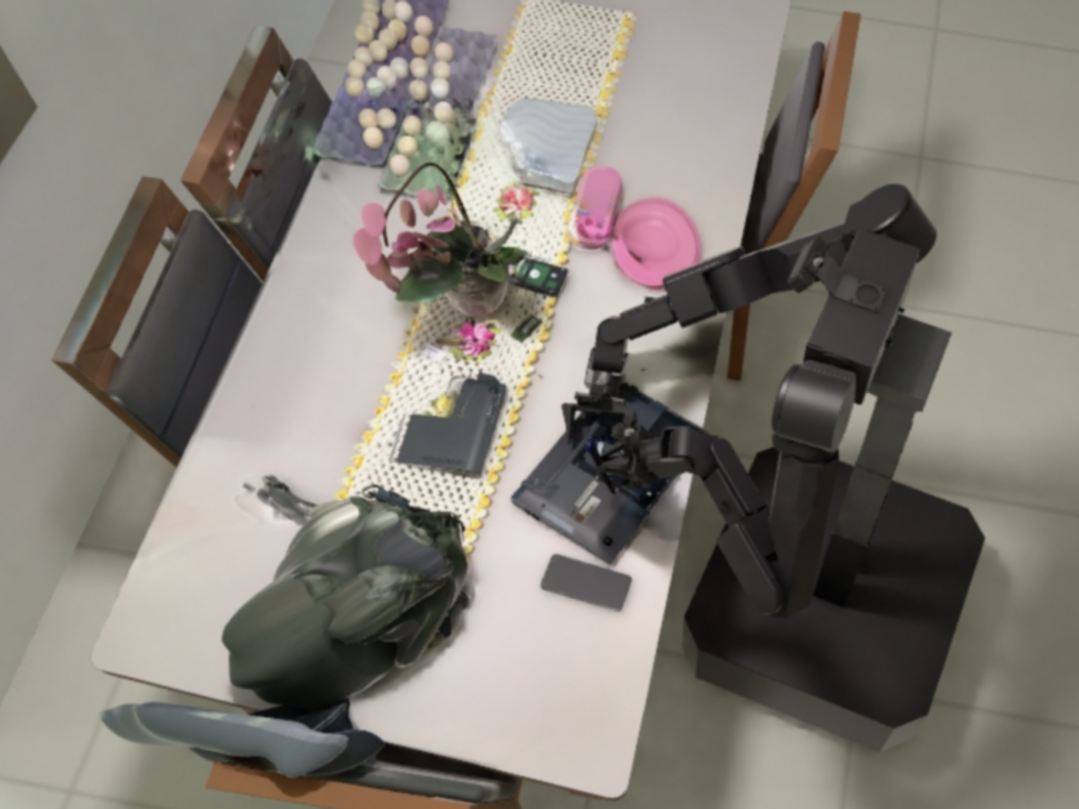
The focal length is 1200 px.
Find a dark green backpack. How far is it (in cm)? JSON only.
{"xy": [378, 612], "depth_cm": 204.0}
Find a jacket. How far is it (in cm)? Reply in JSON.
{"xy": [237, 735], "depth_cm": 191.7}
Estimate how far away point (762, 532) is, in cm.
210.7
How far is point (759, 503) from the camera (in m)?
2.135
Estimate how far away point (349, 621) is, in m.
2.034
